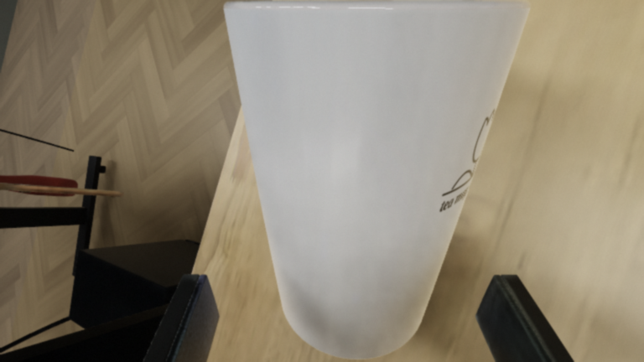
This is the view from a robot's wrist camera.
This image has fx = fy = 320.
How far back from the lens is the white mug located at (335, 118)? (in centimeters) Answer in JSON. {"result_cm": 7.2}
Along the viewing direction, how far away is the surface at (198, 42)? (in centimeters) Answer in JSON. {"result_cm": 132.0}
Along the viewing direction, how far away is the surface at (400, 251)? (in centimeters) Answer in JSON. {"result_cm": 9.4}
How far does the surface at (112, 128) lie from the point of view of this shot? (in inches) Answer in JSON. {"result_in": 62.2}
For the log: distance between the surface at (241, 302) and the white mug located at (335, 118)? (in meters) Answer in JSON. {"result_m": 0.197}
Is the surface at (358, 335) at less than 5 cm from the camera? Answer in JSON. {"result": false}
